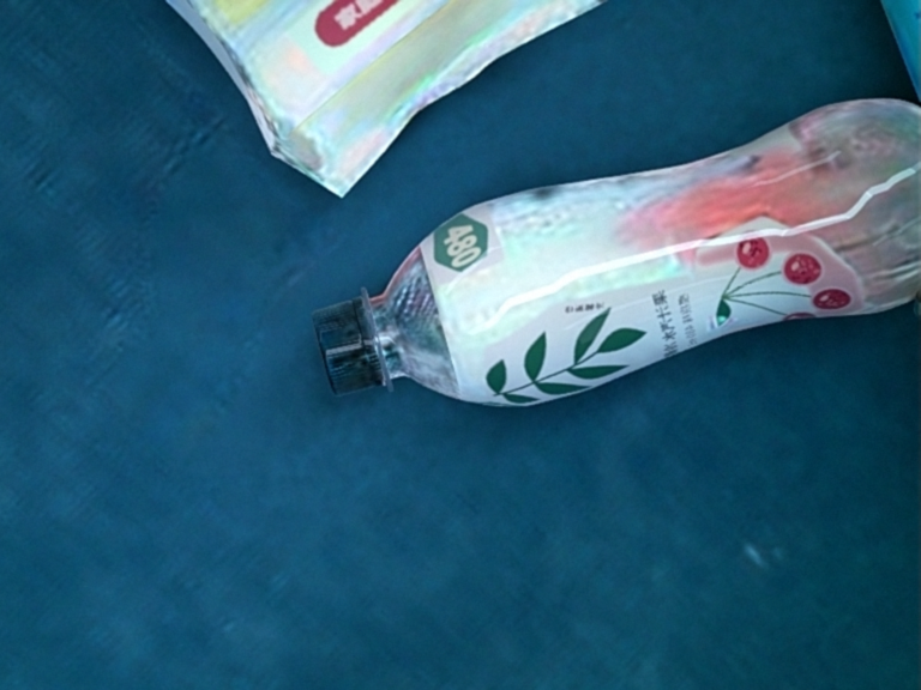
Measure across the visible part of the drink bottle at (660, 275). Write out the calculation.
Physical size ≈ 6.0 cm
Endpoints: (633, 173), (681, 351)
Size in pixels = sqrt((681 - 633)^2 + (351 - 173)^2) = 184 px
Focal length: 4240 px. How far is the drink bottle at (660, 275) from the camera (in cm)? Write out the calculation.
Distance from the camera = focal length * physical size / size in pixels = 4240 * 6.0 / 184 = 138.3 cm
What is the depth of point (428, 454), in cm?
140.7
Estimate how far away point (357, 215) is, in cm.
142.9
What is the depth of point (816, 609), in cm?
138.1
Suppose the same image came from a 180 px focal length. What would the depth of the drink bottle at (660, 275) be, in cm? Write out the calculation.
Distance from the camera = focal length * physical size / size in pixels = 180 * 6.0 / 184 = 5.9 cm
